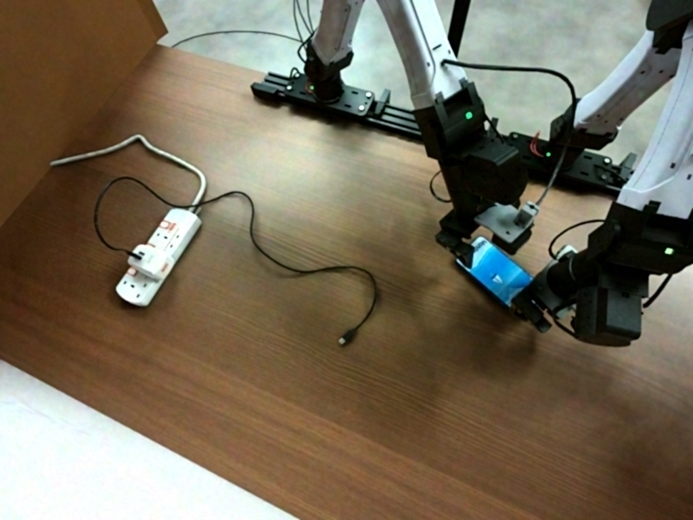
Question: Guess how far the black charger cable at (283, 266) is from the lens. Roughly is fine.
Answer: The depth of the black charger cable at (283, 266) is 28 inches.

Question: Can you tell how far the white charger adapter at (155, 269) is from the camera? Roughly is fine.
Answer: Along the camera's viewing axis, the white charger adapter at (155, 269) is 27 inches out.

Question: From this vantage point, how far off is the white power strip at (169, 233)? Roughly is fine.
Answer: From the lens, the white power strip at (169, 233) is about 30 inches away.

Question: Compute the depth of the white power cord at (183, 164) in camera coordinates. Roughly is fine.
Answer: Seen from the camera, the white power cord at (183, 164) lies at a depth of 33 inches.

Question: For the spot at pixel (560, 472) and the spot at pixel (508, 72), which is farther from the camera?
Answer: Comparing the spot at pixel (508, 72) and the spot at pixel (560, 472), the more distant object is the spot at pixel (508, 72).

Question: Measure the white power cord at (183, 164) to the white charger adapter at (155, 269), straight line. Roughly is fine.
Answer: As the crow flies, the white power cord at (183, 164) to the white charger adapter at (155, 269) is 11 inches.

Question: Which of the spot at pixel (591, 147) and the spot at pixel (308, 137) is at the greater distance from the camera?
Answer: Between the spot at pixel (591, 147) and the spot at pixel (308, 137), the more distant from the lens is the spot at pixel (308, 137).

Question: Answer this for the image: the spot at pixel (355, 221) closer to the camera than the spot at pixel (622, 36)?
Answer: Yes.

